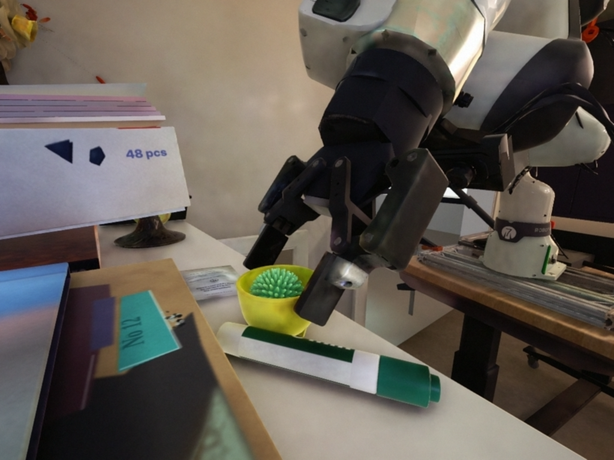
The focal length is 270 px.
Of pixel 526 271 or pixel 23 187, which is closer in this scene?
pixel 23 187

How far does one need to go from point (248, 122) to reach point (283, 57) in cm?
26.7

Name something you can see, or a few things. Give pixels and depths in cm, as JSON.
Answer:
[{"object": "brown stand", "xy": [143, 235], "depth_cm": 38.2}, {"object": "marker", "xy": [251, 345], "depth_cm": 14.9}]

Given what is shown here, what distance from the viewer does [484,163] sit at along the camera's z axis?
19.9cm

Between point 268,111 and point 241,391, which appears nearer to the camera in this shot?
point 241,391

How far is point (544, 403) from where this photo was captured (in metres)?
1.406

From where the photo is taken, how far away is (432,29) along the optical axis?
0.533ft

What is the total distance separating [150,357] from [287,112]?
101.0 cm

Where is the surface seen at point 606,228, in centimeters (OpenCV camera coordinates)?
(113.8, -0.6, 102.4)

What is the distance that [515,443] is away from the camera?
0.113m

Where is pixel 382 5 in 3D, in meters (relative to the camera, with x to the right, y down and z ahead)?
(0.048, -0.144, 0.173)

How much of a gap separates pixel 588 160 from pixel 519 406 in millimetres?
1399

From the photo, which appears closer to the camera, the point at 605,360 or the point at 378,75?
the point at 378,75

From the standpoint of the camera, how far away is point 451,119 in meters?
0.270

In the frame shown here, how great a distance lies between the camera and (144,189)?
169mm

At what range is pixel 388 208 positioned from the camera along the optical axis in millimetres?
129

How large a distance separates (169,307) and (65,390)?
0.137 feet

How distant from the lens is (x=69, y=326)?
0.312ft
